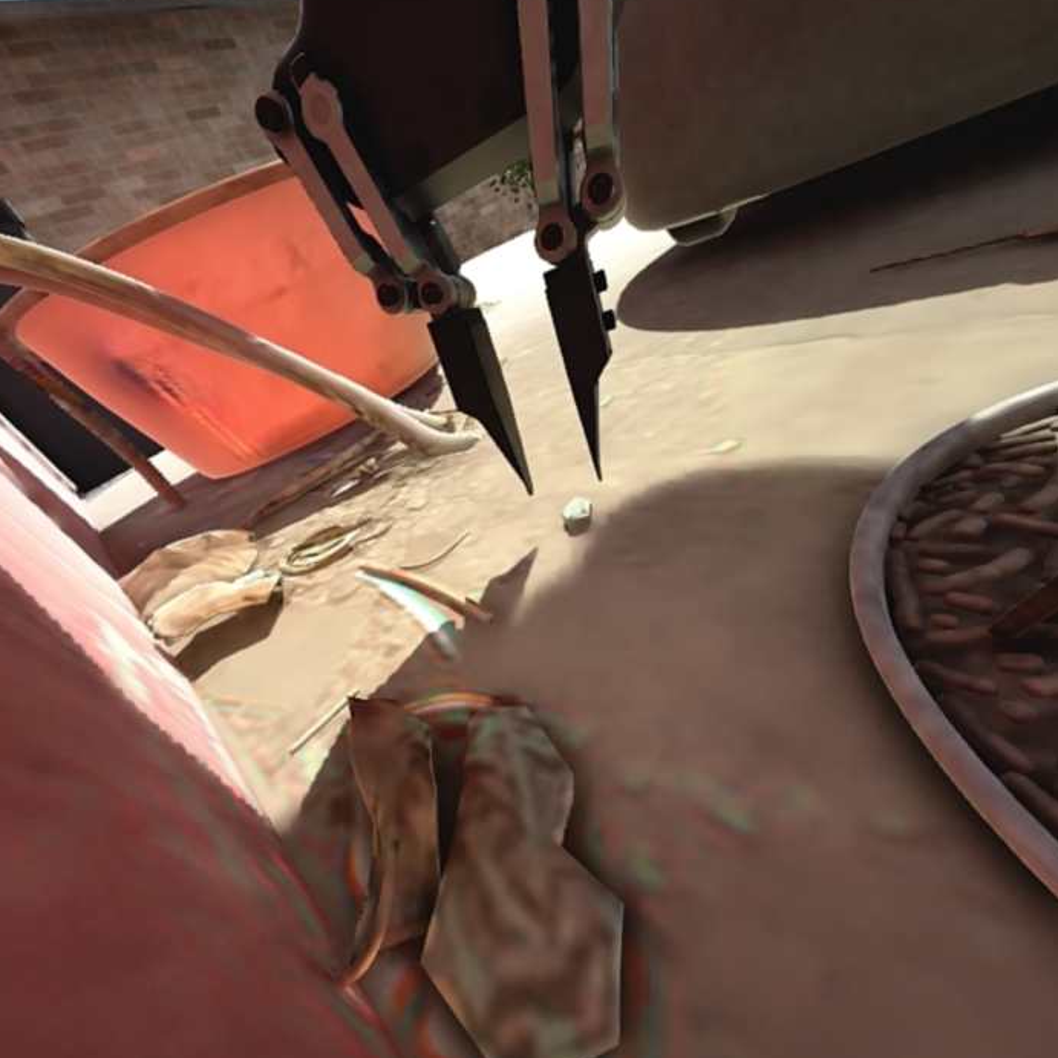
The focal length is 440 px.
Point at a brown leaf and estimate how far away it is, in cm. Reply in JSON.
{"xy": [496, 962], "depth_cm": 6.2}
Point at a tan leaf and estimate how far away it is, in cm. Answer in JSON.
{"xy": [172, 622], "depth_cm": 17.5}
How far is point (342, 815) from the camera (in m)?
0.097
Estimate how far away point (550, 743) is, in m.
0.088
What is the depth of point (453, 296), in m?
0.122
